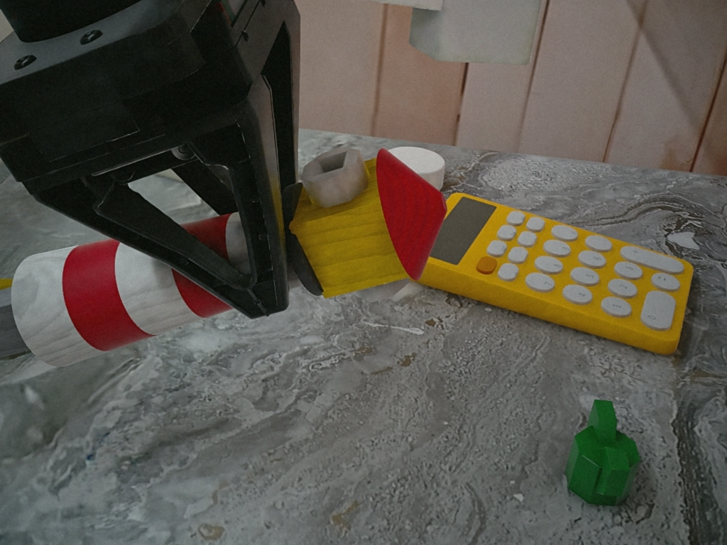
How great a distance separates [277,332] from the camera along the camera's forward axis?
0.405 metres

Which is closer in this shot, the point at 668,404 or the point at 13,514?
the point at 13,514

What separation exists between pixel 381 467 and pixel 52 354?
129mm

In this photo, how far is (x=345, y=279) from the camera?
265 millimetres

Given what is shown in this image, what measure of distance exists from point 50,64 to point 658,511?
0.863 ft

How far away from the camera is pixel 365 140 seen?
60.4cm

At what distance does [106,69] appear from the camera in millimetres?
188

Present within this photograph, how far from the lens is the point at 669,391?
39.0 cm

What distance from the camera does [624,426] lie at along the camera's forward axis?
0.367 metres

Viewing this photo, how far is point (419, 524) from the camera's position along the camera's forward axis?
31.3 centimetres

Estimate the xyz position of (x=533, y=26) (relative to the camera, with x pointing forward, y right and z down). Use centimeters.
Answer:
(21.2, 4.1, -6.0)

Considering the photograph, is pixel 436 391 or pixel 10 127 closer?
pixel 10 127

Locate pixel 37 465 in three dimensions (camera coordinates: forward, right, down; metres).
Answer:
(0.322, -0.120, 0.071)

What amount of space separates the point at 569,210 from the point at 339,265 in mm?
307

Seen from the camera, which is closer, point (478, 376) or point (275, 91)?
point (275, 91)

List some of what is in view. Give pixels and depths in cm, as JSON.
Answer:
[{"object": "small green toy", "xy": [602, 448], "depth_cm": 32.0}, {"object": "yellow calculator", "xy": [617, 280], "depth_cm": 44.3}, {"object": "lighthouse", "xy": [377, 214], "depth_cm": 25.0}]

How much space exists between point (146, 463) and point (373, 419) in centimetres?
9.2

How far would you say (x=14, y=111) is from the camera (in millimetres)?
196
